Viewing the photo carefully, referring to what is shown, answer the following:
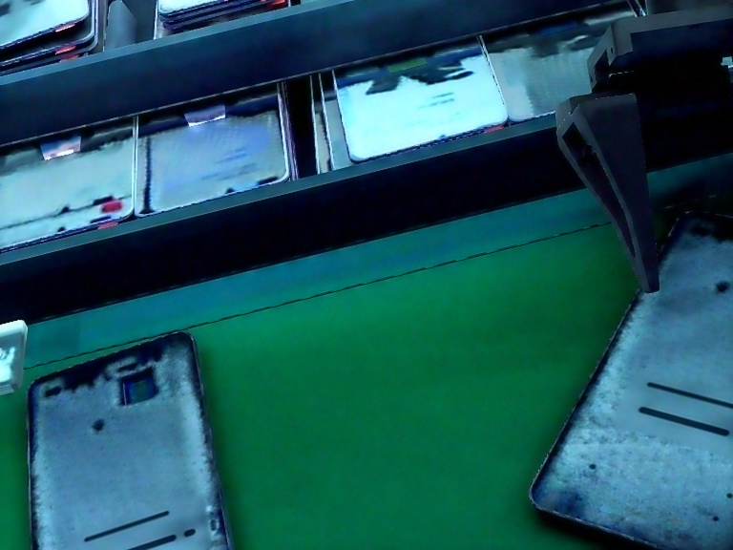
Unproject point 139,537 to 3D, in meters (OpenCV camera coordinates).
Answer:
(-0.086, 0.099, 0.476)

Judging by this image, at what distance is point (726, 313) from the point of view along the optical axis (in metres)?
0.490

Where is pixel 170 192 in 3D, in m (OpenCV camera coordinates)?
(-0.092, -0.039, 0.588)

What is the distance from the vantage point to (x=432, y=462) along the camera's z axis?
48.0cm

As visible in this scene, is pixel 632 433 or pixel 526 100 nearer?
pixel 632 433

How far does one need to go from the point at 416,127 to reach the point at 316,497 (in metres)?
0.188

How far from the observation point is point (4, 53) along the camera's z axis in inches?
25.59

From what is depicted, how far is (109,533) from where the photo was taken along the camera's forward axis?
481 mm

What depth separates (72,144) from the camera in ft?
2.072

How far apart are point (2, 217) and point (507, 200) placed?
24.0cm

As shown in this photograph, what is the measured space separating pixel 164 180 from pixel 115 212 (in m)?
0.028

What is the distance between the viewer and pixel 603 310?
51.6 centimetres

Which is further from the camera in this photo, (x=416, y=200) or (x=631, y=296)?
(x=416, y=200)

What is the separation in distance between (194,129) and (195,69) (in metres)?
0.029

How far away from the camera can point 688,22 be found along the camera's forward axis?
1.545 ft

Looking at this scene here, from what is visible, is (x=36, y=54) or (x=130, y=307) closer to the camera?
(x=130, y=307)

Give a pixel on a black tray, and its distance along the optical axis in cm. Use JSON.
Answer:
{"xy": [189, 247], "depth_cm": 57.3}

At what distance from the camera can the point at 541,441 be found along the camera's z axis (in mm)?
475
